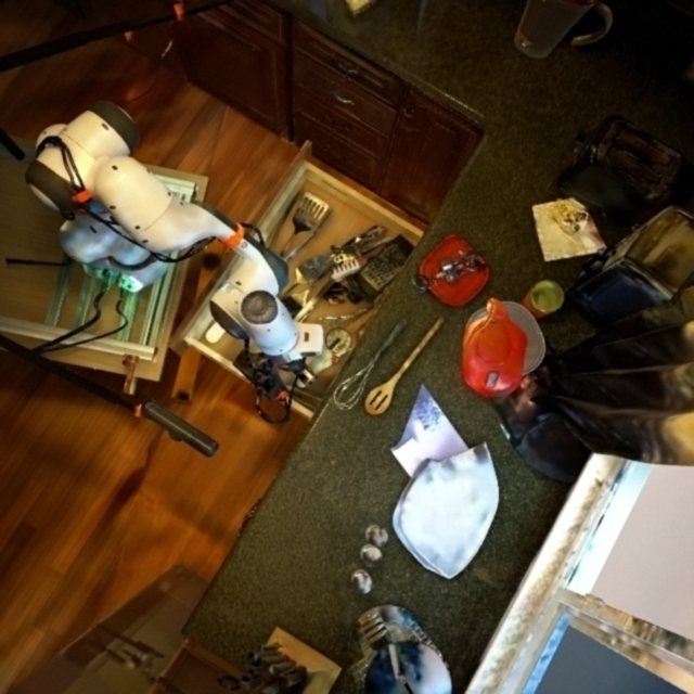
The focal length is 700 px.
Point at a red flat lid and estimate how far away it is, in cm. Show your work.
Position in the image: (442, 287)
Opposite edges: (434, 294), (485, 283)
Size in pixels = √((485 - 434)² + (294 - 283)²) = 52 px
Real size ≈ 13.6 cm
Depth = focal length · real size / size in pixels = 700 · 13.6 / 52 = 183.1 cm
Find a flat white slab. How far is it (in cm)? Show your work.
Position in the image: (461, 504)
Opposite edges: (419, 562), (478, 445)
Size in pixels = √((478 - 419)² + (562 - 445)²) = 131 px
Real size ≈ 31.0 cm
Depth = focal length · real size / size in pixels = 700 · 31.0 / 131 = 165.6 cm
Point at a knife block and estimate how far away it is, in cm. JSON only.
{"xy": [287, 668], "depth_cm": 136.2}
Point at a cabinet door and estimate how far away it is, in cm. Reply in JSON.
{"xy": [251, 79], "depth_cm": 242.5}
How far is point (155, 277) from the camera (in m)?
1.875
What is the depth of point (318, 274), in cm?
194.4
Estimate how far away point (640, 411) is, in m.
1.361
